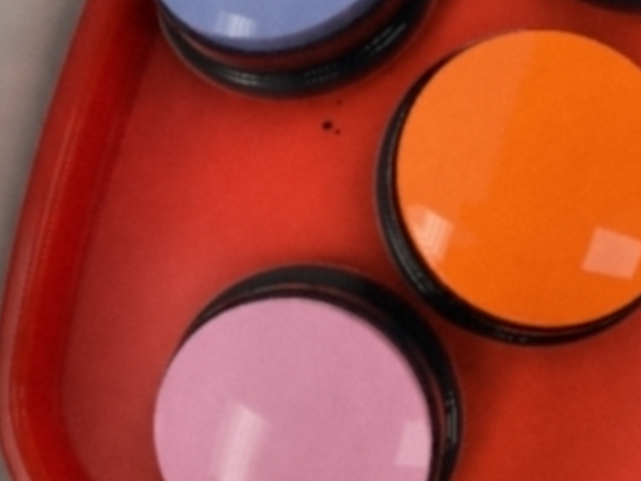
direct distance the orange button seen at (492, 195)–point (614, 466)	9.3 cm
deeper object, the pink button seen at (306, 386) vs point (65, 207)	Point (65, 207)
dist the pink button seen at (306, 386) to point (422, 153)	5.9 cm
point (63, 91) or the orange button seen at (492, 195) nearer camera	The orange button seen at (492, 195)
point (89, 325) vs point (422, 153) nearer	Point (422, 153)
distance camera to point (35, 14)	17.7 cm
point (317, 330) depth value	14.9 cm
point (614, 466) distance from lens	16.6 cm
